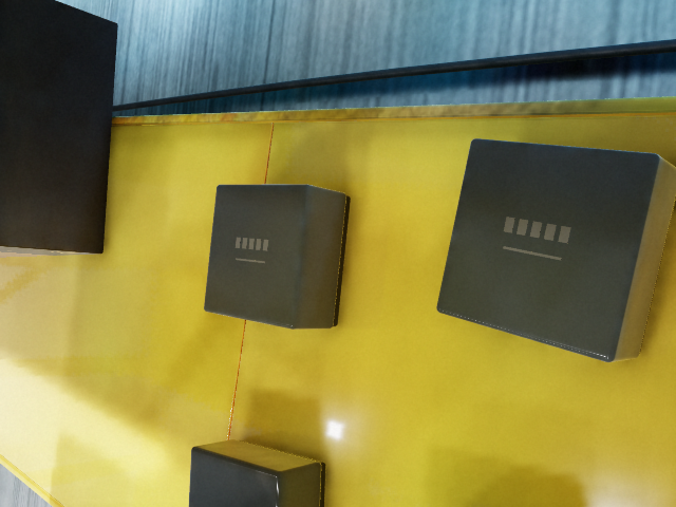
Q1. Distance of the dark grey box at (284, 268) from the lens in centimeters?
A1. 50.4 cm.

Q2. Distance of the surface at (486, 147) from the lens in centimeters?
A2. 39.8 cm.

Q3. Distance of the surface at (483, 485) from the lens in centimeters?
A3. 44.3 cm.

Q4. Distance of the surface at (522, 113) from the lens in centimeters?
A4. 44.5 cm.

